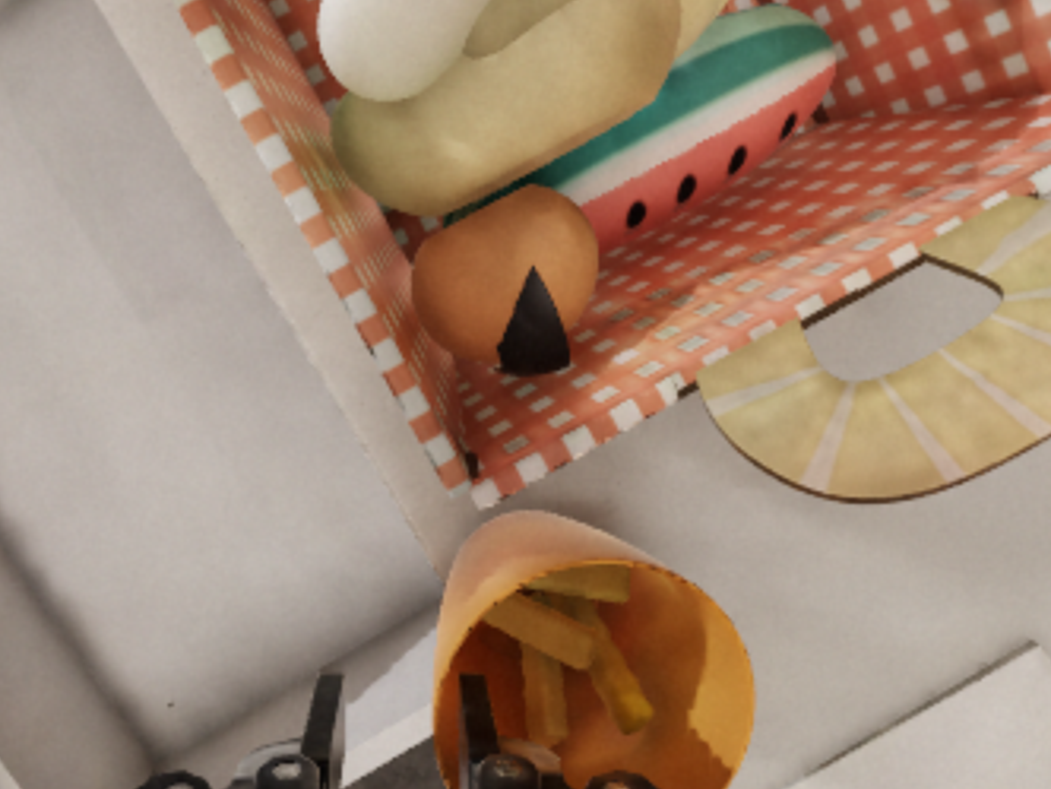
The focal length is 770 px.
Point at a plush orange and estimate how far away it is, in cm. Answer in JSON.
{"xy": [498, 251], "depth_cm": 16.4}
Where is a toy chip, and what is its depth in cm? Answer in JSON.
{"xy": [552, 625], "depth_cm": 22.4}
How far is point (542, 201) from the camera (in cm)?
17.0
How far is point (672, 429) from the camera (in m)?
0.258
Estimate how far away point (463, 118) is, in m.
0.153
